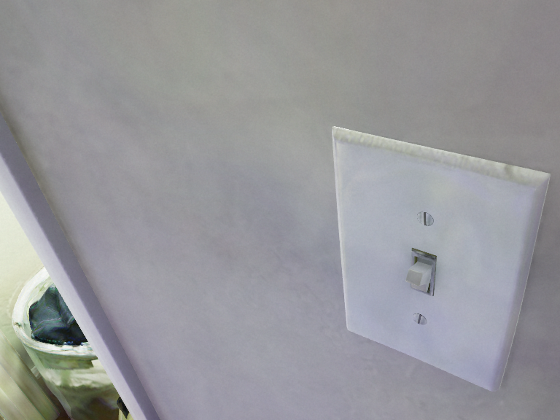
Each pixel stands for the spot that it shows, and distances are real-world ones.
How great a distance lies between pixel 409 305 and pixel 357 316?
0.110ft

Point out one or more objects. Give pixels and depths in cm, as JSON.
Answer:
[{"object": "light switch toggle", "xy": [419, 279], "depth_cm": 20.7}]

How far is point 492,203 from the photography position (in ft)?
0.589

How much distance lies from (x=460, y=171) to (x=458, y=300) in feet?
0.217

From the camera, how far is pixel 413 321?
0.246m

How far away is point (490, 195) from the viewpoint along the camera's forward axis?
7.01 inches

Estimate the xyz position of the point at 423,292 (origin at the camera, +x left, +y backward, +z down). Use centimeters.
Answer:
(-6.3, -22.9, 3.6)

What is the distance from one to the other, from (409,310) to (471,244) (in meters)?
0.058

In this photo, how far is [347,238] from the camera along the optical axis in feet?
0.772

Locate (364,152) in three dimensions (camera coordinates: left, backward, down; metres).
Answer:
(-0.033, -0.199, -0.022)

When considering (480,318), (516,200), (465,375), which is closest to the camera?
(516,200)

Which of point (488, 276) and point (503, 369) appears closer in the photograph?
point (488, 276)

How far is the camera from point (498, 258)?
19.3 cm

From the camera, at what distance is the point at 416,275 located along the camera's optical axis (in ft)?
0.682

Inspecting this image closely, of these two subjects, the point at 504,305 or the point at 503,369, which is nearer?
the point at 504,305

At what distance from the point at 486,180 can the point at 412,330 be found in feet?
0.330

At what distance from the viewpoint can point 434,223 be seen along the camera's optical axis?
0.666 feet

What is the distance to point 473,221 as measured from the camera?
0.190 meters
